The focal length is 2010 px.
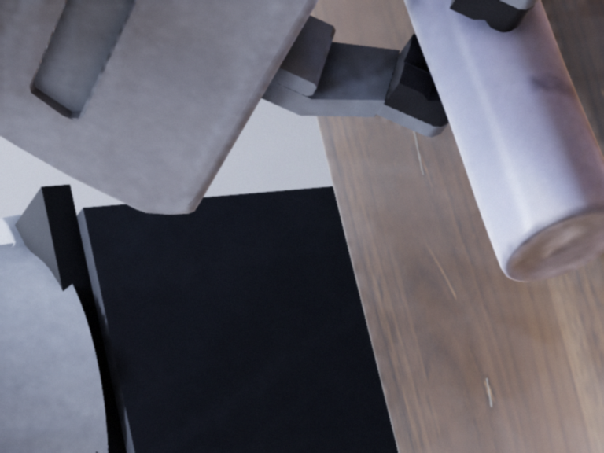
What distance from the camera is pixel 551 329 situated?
54.3 centimetres

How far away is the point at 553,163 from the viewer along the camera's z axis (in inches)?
18.33

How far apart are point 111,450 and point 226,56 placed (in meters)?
0.389

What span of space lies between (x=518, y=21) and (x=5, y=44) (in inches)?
5.22

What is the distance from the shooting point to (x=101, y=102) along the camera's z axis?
0.525 meters

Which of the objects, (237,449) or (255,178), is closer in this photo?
(237,449)

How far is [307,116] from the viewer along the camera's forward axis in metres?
1.594

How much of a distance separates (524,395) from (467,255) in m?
0.046

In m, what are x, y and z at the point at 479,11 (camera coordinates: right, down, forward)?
(0.042, -0.051, 0.478)

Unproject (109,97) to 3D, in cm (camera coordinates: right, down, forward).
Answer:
(-5.0, -3.4, 52.2)

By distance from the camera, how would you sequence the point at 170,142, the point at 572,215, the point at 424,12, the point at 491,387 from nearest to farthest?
the point at 572,215 → the point at 424,12 → the point at 170,142 → the point at 491,387

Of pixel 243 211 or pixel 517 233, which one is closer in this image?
pixel 517 233

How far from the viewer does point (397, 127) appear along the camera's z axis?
2.008 feet

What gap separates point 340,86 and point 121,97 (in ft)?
0.186

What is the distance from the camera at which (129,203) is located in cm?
55.6

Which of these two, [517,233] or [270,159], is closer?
[517,233]

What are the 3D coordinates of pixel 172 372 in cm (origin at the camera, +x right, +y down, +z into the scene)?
(-5.6, 6.3, 87.0)

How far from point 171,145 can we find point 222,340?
361 millimetres

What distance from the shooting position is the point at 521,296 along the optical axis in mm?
556

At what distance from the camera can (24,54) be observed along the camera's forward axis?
51.7 centimetres

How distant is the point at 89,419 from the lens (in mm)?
852

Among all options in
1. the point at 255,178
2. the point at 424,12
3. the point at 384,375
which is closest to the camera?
the point at 424,12

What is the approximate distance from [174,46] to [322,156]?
42.82 inches
